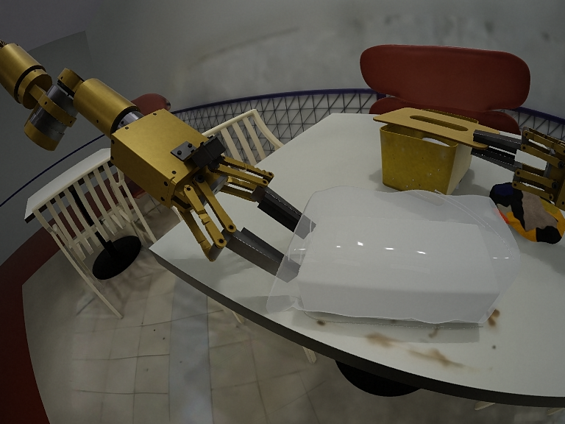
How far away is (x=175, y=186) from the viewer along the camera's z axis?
206mm

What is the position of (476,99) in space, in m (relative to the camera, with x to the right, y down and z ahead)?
(0.641, -0.371, 0.568)

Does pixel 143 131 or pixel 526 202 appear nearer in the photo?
pixel 143 131

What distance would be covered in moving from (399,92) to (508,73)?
415mm

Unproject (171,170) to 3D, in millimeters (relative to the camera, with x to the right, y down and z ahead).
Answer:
(-103, -39, 209)

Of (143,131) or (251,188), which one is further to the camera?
(251,188)

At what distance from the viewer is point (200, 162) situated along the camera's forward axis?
0.712 feet

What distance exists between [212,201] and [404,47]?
0.801 metres

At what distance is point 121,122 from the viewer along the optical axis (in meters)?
0.214

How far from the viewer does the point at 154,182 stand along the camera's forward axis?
0.694ft

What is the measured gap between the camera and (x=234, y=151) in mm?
838

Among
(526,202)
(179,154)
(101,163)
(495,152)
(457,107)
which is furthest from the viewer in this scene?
(101,163)

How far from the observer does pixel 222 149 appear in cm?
22.2

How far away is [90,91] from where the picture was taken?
20.4 centimetres

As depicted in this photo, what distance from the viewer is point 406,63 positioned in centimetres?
64.4

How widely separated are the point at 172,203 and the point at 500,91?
939 mm

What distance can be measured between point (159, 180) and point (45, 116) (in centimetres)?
21.1
